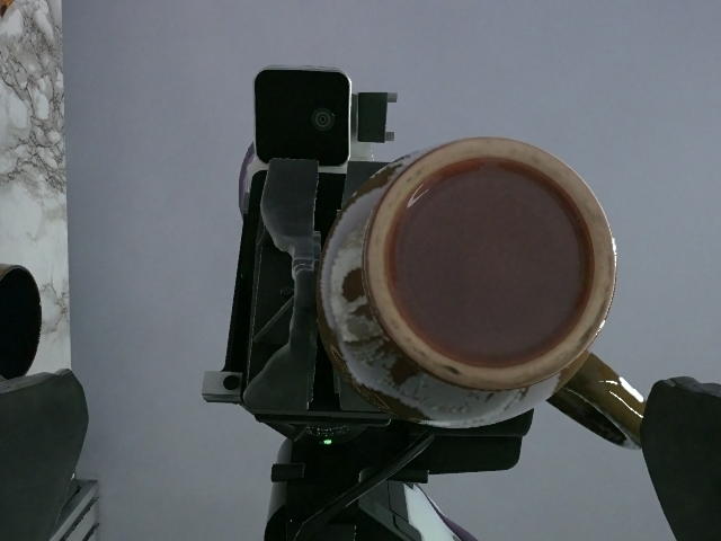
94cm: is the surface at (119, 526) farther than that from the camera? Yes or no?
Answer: No
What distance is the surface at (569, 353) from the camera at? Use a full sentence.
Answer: The surface at (569, 353) sits 11.3cm from the camera.
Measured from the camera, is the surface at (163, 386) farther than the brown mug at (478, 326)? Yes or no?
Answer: Yes
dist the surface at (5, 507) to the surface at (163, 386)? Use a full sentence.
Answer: The actual distance between the surface at (5, 507) and the surface at (163, 386) is close to 66.9cm.
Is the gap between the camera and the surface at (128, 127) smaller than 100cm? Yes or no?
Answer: Yes
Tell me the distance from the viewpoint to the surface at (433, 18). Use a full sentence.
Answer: The surface at (433, 18) has a depth from the camera of 66.7cm.
